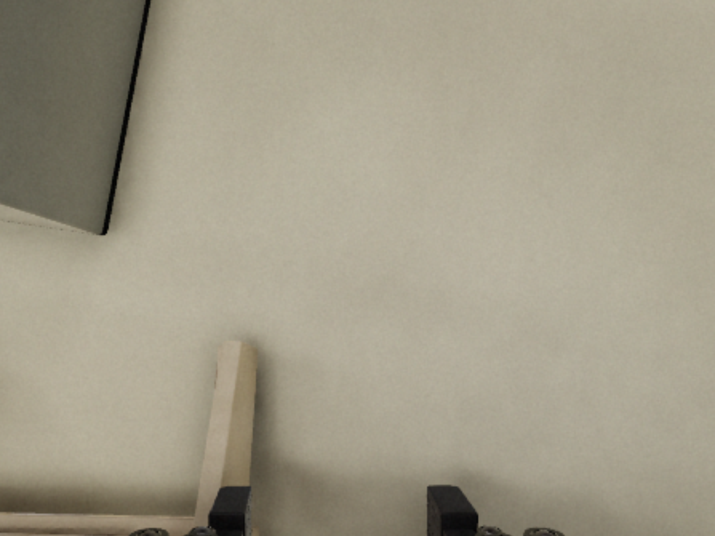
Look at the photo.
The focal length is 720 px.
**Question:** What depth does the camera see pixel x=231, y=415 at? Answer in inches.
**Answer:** 7.0 in.

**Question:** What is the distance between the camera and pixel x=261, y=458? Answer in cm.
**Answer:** 20.1 cm.

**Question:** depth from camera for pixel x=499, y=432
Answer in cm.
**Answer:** 19.1 cm.

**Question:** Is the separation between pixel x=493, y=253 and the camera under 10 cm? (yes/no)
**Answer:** No.

